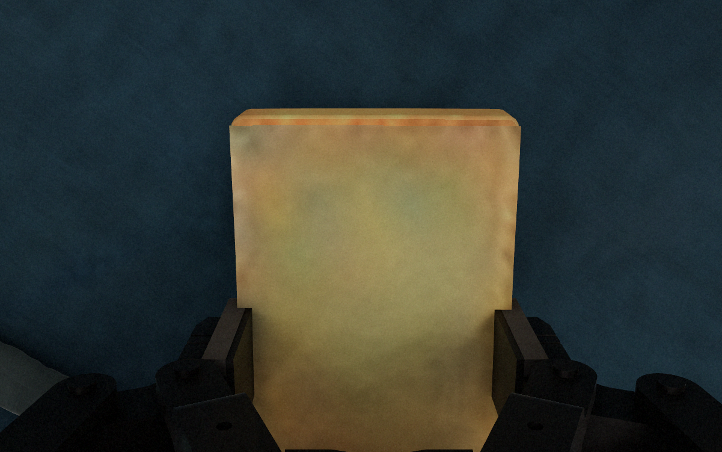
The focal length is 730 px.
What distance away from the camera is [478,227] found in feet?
0.564

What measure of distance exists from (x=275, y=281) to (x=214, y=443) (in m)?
0.068

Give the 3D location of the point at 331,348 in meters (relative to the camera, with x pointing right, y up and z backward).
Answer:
(-0.007, -0.030, -0.177)

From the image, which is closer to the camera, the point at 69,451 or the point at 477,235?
the point at 69,451

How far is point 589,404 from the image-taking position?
0.428 feet

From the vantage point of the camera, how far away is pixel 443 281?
0.174 m

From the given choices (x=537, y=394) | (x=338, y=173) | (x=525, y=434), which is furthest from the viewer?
(x=338, y=173)

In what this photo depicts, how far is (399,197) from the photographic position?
0.171 m

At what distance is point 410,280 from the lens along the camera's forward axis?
0.174m

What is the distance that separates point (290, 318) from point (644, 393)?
81mm

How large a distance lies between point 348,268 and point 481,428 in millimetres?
52

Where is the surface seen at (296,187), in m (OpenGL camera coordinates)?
(-0.015, 0.009, -0.171)

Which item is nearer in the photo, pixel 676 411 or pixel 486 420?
pixel 676 411

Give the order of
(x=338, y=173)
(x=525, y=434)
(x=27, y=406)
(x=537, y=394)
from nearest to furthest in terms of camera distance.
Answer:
(x=525, y=434) < (x=537, y=394) < (x=338, y=173) < (x=27, y=406)

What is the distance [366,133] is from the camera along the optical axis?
0.551 ft

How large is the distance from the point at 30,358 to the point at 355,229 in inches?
5.93

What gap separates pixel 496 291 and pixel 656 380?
4.5cm

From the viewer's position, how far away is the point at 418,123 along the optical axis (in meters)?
0.168

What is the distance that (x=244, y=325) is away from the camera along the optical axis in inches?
6.53

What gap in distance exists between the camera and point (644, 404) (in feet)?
0.438

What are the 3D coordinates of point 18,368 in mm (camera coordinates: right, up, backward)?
(-118, -49, -251)

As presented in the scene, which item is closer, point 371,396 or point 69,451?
point 69,451
